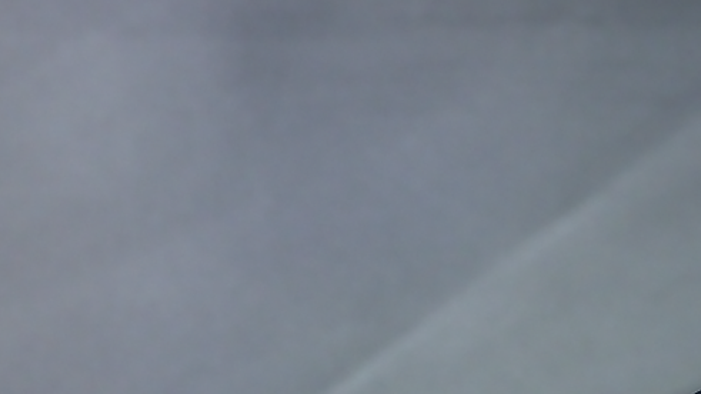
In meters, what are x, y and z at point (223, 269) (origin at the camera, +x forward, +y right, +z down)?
(0.197, -0.023, 0.013)

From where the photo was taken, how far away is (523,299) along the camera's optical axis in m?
0.21

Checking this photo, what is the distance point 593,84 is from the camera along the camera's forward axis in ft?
0.59

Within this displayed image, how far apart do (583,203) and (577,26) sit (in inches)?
1.40

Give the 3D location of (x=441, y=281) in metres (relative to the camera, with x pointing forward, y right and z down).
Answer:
(0.204, 0.017, 0.016)

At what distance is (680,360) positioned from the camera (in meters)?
0.22

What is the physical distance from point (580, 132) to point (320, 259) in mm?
50

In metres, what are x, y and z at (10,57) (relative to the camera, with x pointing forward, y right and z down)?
(0.168, -0.052, -0.021)

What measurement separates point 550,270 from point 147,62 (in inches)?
3.31

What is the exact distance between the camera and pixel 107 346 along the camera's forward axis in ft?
0.68

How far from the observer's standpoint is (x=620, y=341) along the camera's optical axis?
0.715ft

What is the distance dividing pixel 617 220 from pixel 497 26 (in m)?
0.05

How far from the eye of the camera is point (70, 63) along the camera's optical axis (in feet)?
0.56

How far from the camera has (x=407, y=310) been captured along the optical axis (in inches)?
8.17

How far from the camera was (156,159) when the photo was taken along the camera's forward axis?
7.15 inches

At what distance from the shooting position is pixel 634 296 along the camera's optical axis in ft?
0.69
